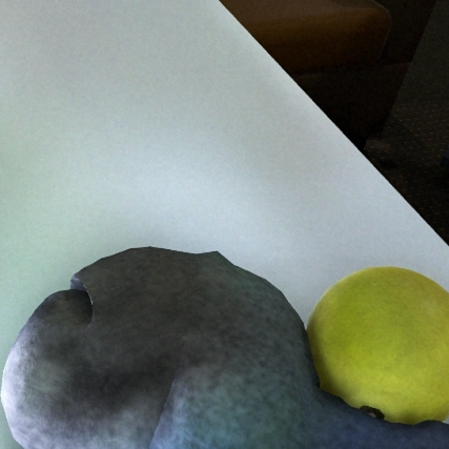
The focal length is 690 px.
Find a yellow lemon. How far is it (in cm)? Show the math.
Pixel: (384, 317)
Edges: (384, 267), (384, 419)
Apparent span = 419 − 267 = 152 px
True span ≈ 6.2 cm
Distance from the camera = focal length × true span / apparent span = 690 × 6.2 / 152 = 28.1 cm
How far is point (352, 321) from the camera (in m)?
0.27
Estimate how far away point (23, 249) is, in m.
0.37
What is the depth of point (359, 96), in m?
1.61
